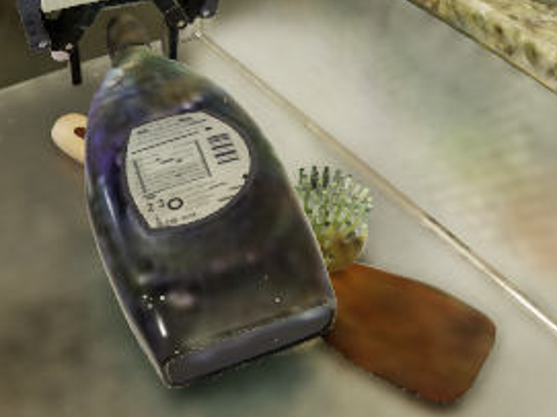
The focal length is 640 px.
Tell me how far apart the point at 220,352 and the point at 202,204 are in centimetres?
7.6

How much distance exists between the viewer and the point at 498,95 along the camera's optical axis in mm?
340

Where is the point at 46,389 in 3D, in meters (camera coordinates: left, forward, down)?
(0.122, 0.307, 0.091)

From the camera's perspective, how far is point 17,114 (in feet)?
1.518

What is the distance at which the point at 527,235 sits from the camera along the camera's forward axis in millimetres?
359

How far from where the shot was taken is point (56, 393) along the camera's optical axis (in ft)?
1.006

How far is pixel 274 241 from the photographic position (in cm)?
31.8

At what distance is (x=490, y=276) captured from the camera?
39.2 cm

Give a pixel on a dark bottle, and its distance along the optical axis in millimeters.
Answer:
[200, 187], 335 millimeters

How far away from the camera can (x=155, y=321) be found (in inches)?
11.54

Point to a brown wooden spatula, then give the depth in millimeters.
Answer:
[399, 337], 350 millimeters

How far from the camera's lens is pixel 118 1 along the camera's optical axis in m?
0.393

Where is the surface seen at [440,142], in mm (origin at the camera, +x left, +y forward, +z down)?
(-101, 389, -42)
